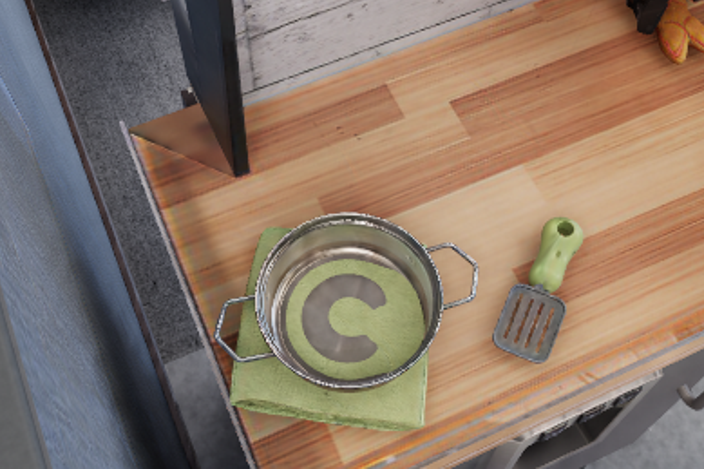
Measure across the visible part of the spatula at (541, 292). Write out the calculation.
Physical size ≈ 8.7 cm
Edge pixels: (516, 356), (571, 219)
Size in the image = sqrt((571 - 516)^2 + (356 - 219)^2) = 148 px
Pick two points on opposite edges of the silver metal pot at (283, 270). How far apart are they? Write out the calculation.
Physical size ≈ 10.1 cm
Edge pixels: (277, 242), (415, 363)
Size in the image = sqrt((415 - 277)^2 + (363 - 242)^2) = 184 px
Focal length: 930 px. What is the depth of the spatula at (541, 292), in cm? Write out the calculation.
Distance from the camera = focal length * physical size / size in the image = 930 * 8.7 / 148 = 54.7 cm
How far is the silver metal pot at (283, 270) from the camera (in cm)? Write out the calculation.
Distance from the camera = focal length * physical size / size in the image = 930 * 10.1 / 184 = 51.0 cm
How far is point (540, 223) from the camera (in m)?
0.560
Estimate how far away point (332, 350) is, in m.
0.514
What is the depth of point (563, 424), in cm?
63.0
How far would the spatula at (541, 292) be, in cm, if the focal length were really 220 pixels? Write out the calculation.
Distance from the camera = focal length * physical size / size in the image = 220 * 8.7 / 148 = 12.9 cm
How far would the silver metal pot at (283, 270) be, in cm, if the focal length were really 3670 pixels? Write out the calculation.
Distance from the camera = focal length * physical size / size in the image = 3670 * 10.1 / 184 = 201.5 cm
